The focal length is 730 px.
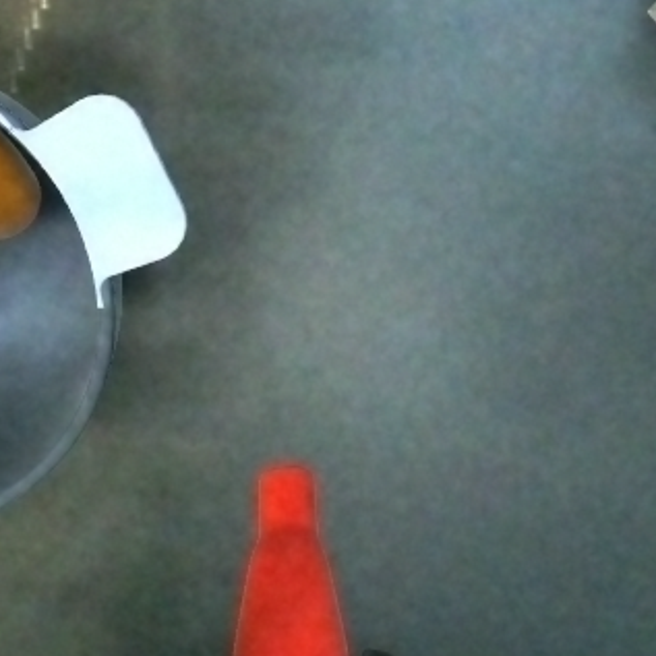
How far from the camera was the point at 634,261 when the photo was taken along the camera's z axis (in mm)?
233

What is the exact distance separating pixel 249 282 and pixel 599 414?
0.12 meters

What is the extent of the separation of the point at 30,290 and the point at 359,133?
0.11m

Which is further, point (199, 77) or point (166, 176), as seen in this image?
point (199, 77)

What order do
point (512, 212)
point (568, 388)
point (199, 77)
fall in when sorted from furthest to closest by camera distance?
1. point (568, 388)
2. point (512, 212)
3. point (199, 77)

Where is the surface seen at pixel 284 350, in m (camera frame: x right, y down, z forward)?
(-0.014, 0.007, 0.232)

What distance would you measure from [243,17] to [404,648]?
21.8 cm

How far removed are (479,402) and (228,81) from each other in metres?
0.13

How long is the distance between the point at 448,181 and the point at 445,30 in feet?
0.14

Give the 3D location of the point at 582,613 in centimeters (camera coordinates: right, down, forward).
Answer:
(8.8, 9.9, 27.4)

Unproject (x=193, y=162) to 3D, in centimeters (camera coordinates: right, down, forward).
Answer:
(-4.0, -4.9, 21.0)

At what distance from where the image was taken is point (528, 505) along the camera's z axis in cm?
25.8

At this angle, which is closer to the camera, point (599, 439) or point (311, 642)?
point (311, 642)

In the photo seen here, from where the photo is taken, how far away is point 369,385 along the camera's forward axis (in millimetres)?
238

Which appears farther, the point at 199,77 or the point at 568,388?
the point at 568,388

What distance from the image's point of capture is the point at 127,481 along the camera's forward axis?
0.793ft

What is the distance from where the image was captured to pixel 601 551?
0.873ft

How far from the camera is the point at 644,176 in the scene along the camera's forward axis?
22.4 centimetres

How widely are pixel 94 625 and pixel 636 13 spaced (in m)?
0.26

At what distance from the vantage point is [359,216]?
0.722ft

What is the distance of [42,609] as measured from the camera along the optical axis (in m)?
0.25

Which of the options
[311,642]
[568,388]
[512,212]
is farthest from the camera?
[568,388]

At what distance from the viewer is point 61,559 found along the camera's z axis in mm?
249
